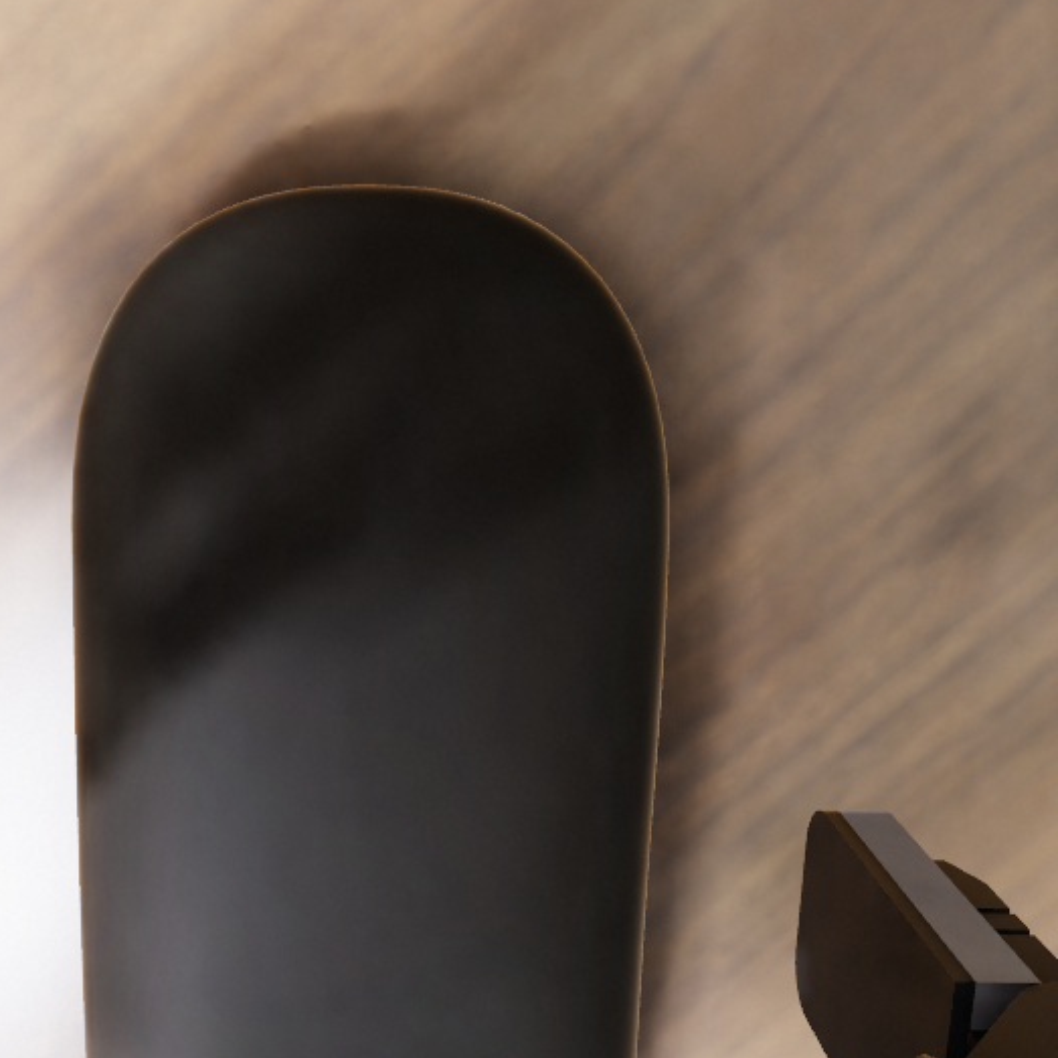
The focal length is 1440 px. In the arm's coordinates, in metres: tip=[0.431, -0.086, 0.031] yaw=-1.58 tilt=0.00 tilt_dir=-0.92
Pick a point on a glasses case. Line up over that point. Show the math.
Glasses case: pixel (259, 482)
Where the gripper would land: (383, 830)
Gap right in the image ≈ -0.014 m
Gap up in the image ≈ 0.039 m
Image right, in the arm's axes = (cos(yaw), sin(yaw)) = (cos(-1.58), sin(-1.58)) = (-0.009, -1.000)
Image up, in the arm's axes = (-sin(yaw), cos(yaw)) = (1.000, -0.009)
Move = gap right * image right + gap up * image up = -0.014 * (-0.009, -1.000) + 0.039 * (1.000, -0.009) = (0.039, 0.014) m
New position = tip + move = (0.431, -0.086) + (0.039, 0.014) = (0.470, -0.072) m
Distance to move = sqrt(0.039^2 + 0.014^2) = 0.041 m
Lined up already (within 0.02 m)? 0.041 >= 0.02, so no
